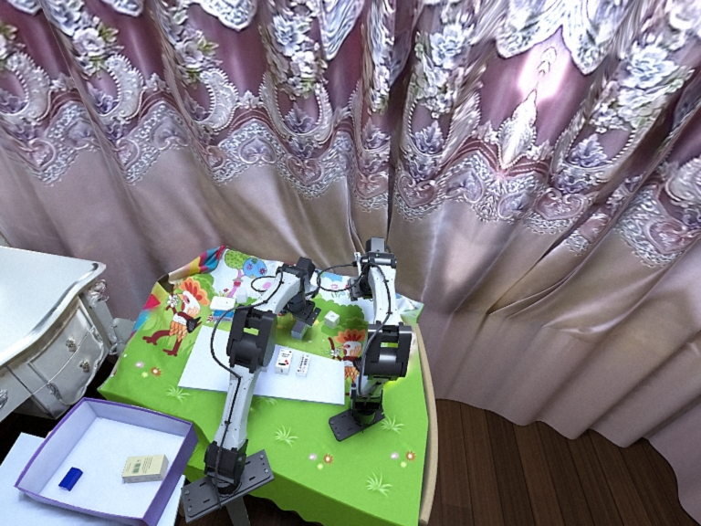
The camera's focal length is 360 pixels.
Measured in 3D, the distance from the beige box at (141, 473) to the colourful cloth at (189, 269) is 25.3 inches.
The z-distance from the camera to point (301, 296) is 41.3 inches.
The beige box at (141, 473) is at a depth of 37.2 inches.
Measured from the camera, the purple storage box at (99, 436) is 41.4 inches away.
